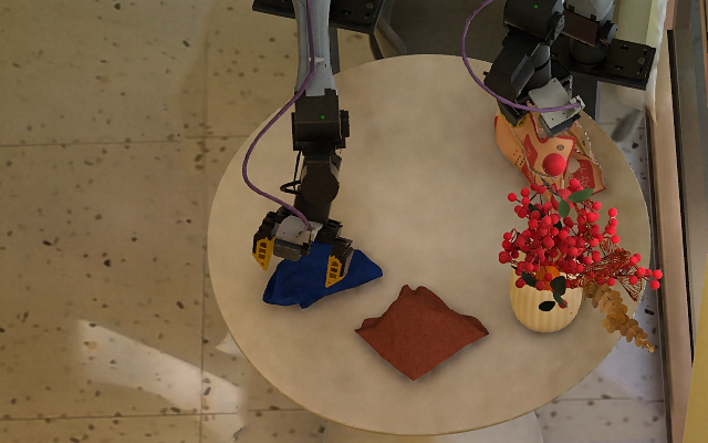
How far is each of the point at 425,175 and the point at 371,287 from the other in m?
0.23

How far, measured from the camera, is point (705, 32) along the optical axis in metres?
4.48

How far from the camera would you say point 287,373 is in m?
4.40

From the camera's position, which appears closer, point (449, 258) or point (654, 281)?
point (654, 281)

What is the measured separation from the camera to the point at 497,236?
4521 millimetres

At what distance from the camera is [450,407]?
436.0 cm

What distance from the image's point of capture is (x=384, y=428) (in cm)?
434.4

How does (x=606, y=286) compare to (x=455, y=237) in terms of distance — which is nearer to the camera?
(x=606, y=286)

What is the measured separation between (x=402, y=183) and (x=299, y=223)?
330 millimetres

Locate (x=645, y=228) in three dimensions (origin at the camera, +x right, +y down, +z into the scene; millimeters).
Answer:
(462, 11, 4519)

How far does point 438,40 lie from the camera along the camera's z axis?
507.5 centimetres

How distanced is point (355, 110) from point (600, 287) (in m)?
0.68

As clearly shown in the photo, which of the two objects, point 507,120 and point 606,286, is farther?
point 507,120

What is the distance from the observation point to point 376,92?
4.68 metres

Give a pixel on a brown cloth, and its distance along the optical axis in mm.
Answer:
[412,319], 4392 mm

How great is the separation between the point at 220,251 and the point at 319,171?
1.177ft

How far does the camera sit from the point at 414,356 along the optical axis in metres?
4.38

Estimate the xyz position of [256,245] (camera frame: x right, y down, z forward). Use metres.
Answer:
(-0.149, 0.036, 4.355)
